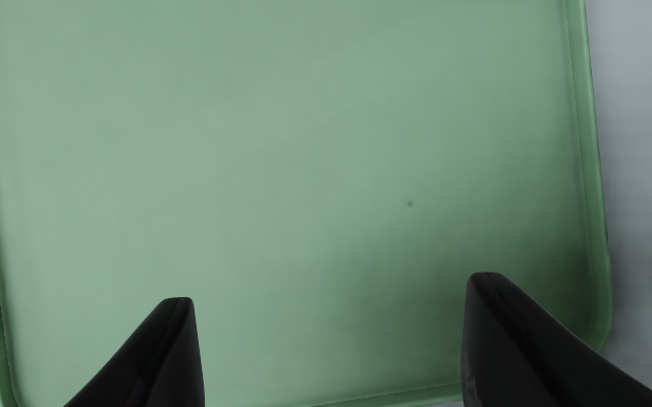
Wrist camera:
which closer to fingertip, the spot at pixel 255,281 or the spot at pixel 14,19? the spot at pixel 255,281
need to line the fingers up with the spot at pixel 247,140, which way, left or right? I'm going with left.
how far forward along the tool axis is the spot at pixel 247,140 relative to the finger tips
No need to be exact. 8 inches or so.
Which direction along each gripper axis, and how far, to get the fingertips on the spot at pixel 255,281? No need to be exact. Shift 1 inch to the left, 4 inches down and 7 inches forward.
